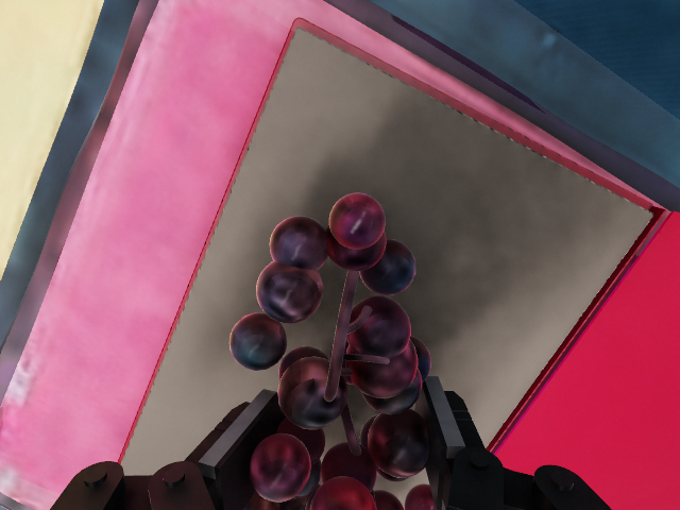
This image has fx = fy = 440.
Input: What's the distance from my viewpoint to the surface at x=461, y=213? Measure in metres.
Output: 0.168
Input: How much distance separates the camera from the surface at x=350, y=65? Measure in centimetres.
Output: 15.2
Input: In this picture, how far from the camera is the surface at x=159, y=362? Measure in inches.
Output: 7.7
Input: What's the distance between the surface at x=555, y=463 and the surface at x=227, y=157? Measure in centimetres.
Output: 19.7
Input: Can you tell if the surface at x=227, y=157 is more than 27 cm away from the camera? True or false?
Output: False
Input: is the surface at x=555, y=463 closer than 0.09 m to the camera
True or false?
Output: False
